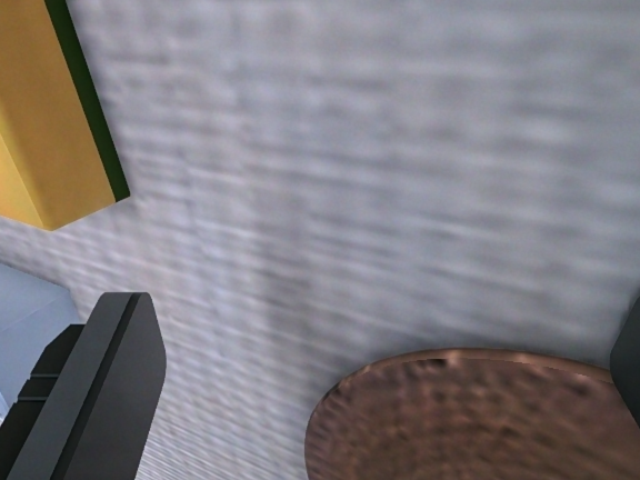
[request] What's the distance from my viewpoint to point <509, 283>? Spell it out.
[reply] Eleven centimetres
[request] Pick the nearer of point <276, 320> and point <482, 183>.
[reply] Point <482, 183>
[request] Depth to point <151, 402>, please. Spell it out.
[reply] Nine centimetres
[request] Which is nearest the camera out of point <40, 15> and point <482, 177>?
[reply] Point <482, 177>
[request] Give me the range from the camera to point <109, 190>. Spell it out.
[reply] Fourteen centimetres
